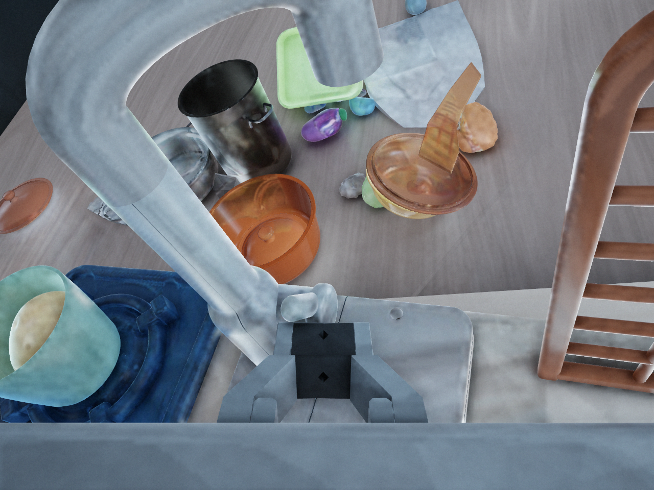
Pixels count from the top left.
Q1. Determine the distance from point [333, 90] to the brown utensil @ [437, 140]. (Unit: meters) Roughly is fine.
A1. Approximately 0.16 meters.

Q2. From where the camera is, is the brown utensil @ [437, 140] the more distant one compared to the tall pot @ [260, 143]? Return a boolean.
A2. false

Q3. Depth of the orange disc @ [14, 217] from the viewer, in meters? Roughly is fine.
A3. 0.51 meters.

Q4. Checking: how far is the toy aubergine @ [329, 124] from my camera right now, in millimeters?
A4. 431 millimeters, roughly.

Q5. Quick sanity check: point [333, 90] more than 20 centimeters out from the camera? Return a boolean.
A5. true

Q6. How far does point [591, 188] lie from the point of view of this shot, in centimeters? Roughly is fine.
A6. Roughly 9 centimeters from the viewpoint.

